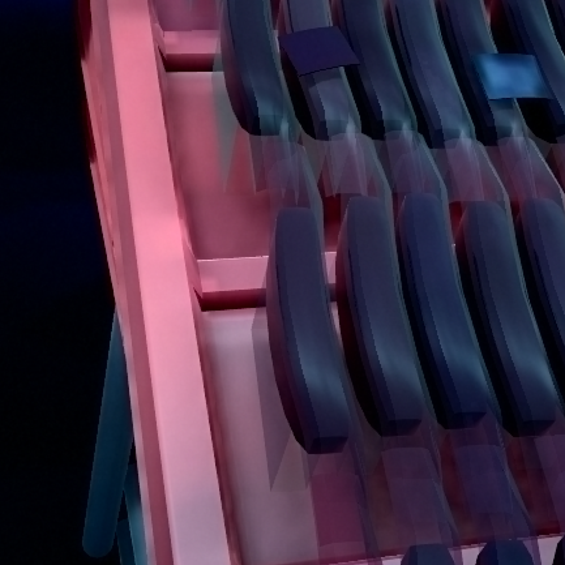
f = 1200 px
In this image, which is closer: the surface at [154, 283] or the surface at [137, 47]? -> The surface at [154, 283].
The surface at [198, 215] — depth? -> 46.2 cm.
How far is the surface at [33, 60] from where the picture was taken? -> 137.0 cm.
Next, the distance between the surface at [154, 283] and the surface at [491, 54]. -> 14.8 cm.
camera to the surface at [197, 328] distance pls -> 41.1 cm.
Can you tell how far the surface at [491, 54] is from the camera? -> 43.7 cm.
I want to know how far the surface at [148, 167] is from the camera. -> 44.6 cm.
how far between the surface at [198, 215] and the surface at [33, 60] -> 96.9 cm.
